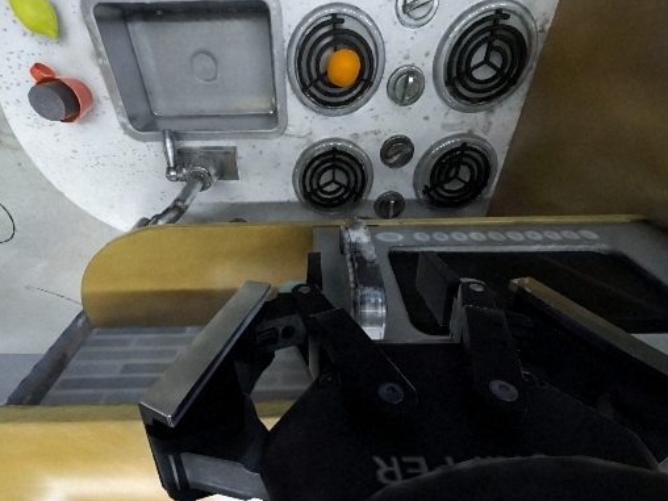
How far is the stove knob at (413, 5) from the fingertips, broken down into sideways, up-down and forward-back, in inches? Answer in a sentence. Your fingertips get to the stove knob at (413, 5) if you move the hand 3.7 in right, 7.6 in up and 12.3 in forward.
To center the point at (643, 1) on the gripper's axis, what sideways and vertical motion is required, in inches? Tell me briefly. Go 11.2 in right and 6.7 in up.
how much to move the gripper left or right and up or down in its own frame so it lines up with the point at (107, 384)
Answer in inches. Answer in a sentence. It's 9.2 in left and 6.9 in down in the gripper's frame.
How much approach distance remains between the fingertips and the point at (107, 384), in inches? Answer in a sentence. Counting only the direction the gripper points, the point at (107, 384) is ahead of the jaw tips by 3.3 in.
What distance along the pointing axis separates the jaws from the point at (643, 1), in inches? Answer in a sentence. Only counting the approach direction, the point at (643, 1) is forward of the fingertip plane by 8.2 in.
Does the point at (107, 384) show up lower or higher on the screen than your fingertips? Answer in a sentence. In the shot, the point at (107, 384) appears lower than the fingertips.
